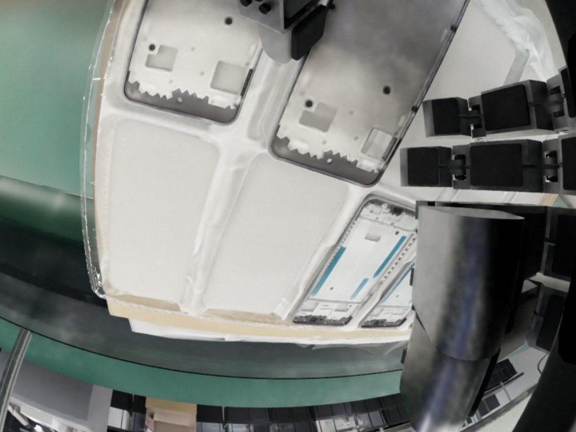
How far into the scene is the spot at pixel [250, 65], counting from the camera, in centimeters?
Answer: 13.8 cm
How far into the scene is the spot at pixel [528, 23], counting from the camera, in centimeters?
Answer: 12.2 cm
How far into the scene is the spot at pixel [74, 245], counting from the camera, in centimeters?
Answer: 45.1 cm
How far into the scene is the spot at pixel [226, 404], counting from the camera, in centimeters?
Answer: 103.0 cm
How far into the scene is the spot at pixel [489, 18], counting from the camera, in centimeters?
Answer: 13.1 cm
